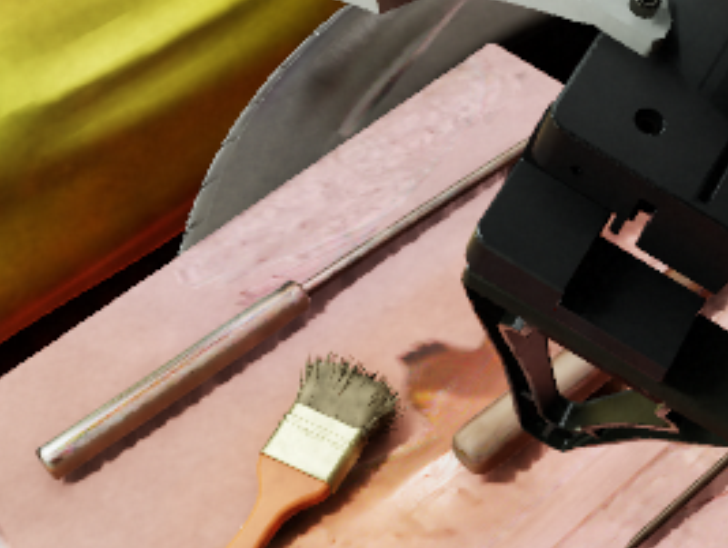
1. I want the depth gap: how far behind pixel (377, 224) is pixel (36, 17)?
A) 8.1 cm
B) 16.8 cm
B
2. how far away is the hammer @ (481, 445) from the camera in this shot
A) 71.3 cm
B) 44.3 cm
A
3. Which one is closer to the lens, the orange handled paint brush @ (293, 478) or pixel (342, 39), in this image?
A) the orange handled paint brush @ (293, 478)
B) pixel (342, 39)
A
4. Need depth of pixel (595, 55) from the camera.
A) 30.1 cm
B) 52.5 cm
A
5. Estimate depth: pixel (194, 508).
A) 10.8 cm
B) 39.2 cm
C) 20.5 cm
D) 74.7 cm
D
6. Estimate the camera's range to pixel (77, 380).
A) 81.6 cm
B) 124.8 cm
A
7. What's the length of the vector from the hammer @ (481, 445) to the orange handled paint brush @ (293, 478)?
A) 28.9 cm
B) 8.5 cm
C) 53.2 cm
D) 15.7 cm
B
